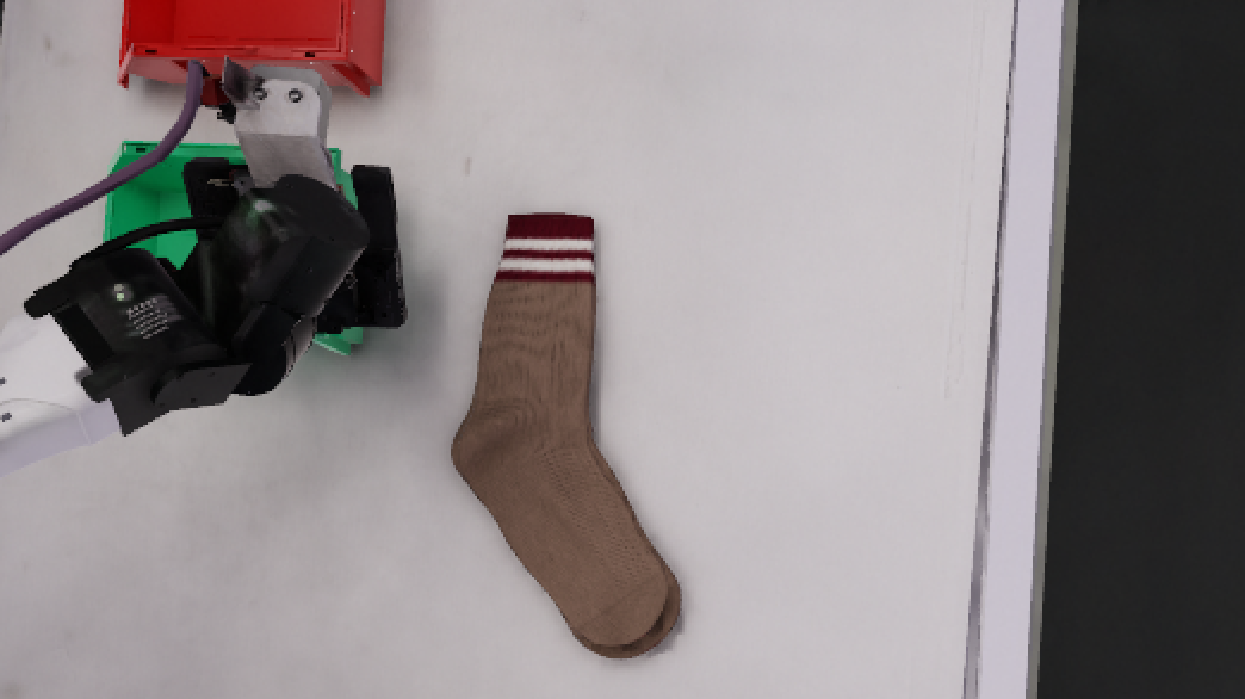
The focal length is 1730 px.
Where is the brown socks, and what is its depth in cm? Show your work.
Position in the image: (564, 511)
Opposite edges: (505, 245), (587, 639)
Span in the image = √((587 - 505)² + (639 - 245)²) = 402 px
Real span ≈ 26.9 cm
Distance from the camera = focal length × real span / span in the image = 1730 × 26.9 / 402 = 115.8 cm
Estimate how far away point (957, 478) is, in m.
1.11
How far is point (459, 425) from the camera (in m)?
1.16
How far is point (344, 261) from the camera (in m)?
0.93
